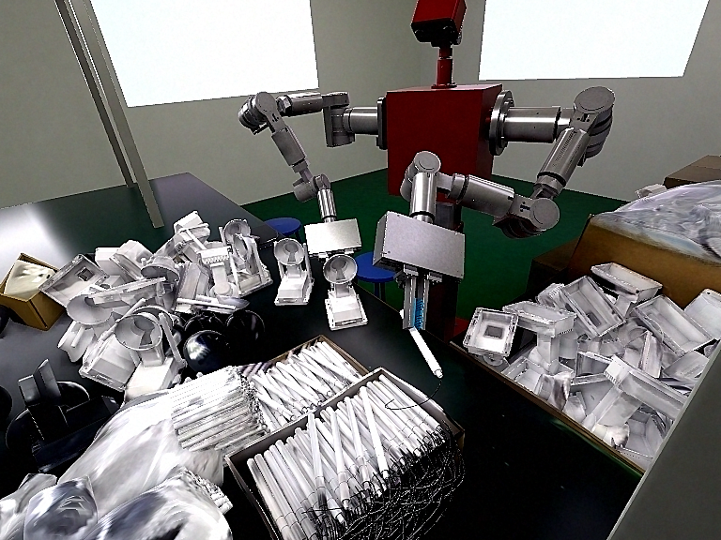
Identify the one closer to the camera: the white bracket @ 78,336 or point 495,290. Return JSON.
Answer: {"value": "white bracket @ 78,336"}
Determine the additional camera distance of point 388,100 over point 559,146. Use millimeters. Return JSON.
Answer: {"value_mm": 233}
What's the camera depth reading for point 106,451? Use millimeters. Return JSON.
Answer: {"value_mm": 509}
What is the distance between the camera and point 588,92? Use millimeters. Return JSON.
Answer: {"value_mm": 767}
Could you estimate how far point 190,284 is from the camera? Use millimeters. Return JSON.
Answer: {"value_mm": 914}
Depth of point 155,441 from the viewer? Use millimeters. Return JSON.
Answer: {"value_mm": 506}
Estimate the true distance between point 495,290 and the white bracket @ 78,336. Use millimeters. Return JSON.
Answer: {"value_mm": 2156}
